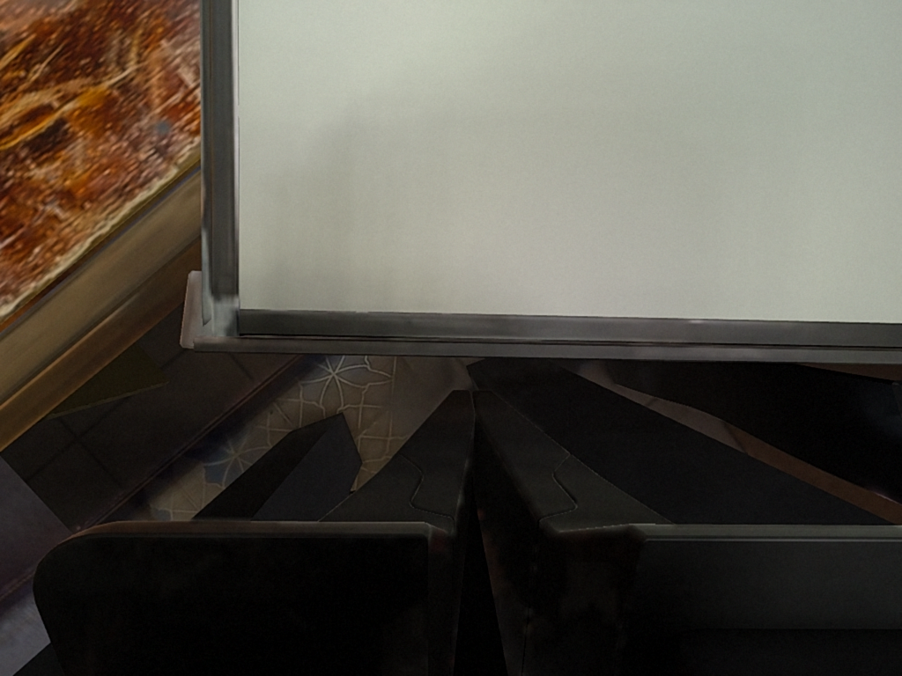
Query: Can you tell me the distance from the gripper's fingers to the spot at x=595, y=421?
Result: 437 mm
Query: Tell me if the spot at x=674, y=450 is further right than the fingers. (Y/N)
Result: Y
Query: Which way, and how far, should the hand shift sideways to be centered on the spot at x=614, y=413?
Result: Right by 170 mm
